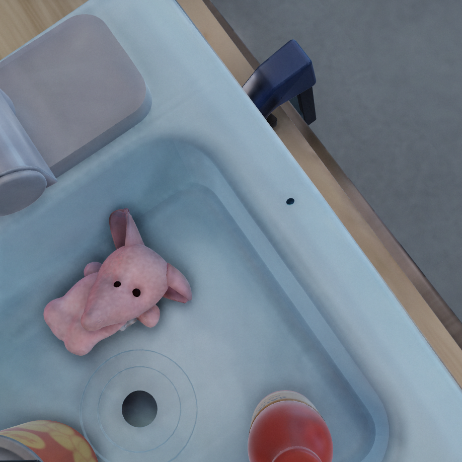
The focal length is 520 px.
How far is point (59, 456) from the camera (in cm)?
22.4
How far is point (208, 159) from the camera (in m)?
0.232
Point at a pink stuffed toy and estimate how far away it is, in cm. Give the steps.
Location: (128, 298)
Edge pixels: (55, 335), (156, 252)
Apparent size = √((156 - 55)² + (335 - 252)²) = 131 px
Real size ≈ 6.2 cm
Distance = focal length · real size / apparent size = 520 · 6.2 / 131 = 24.6 cm
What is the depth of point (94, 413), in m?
0.265
